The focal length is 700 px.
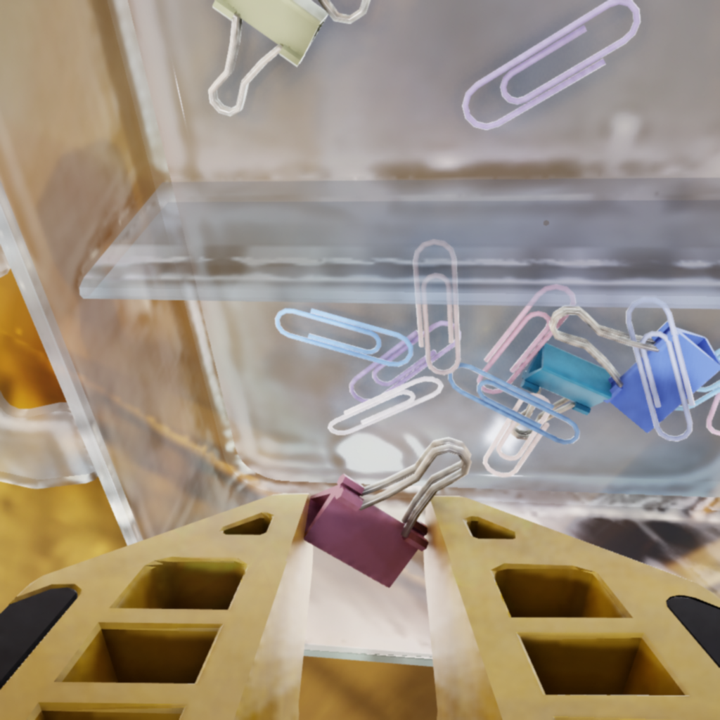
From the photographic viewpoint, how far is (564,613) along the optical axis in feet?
0.26

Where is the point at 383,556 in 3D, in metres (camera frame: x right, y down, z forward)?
(0.003, 0.027, 0.095)

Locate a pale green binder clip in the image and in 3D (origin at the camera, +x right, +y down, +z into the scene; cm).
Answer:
(298,24), at (-0.9, -5.0, 10.3)

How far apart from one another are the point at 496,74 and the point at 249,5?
3.9cm

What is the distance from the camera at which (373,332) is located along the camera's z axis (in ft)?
0.45

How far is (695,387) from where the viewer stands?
5.04 inches

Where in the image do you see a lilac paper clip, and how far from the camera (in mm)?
(662, 335), 126 mm

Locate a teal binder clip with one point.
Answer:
(550,370)

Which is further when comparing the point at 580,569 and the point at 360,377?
the point at 360,377

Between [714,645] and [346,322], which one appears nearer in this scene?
[714,645]

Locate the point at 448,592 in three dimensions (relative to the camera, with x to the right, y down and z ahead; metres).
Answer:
(0.010, 0.025, 0.076)

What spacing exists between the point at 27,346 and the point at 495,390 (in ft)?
0.34

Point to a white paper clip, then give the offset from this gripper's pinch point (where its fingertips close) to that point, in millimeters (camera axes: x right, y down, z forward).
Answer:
(380, 398), offset (3, -15, 47)

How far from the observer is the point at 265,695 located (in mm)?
65

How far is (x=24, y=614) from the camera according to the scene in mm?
65

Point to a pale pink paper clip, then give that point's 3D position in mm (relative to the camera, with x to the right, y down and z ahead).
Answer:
(455,323), at (18, -7, 134)

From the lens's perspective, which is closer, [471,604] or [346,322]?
[471,604]

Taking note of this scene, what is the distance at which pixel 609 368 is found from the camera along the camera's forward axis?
0.434 ft

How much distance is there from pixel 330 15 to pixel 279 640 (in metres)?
0.09

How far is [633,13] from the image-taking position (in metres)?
0.10

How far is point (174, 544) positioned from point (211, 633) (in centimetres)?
1.8

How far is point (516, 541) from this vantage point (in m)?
0.08

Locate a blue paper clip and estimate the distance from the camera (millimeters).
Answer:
(410, 345), 138 millimeters
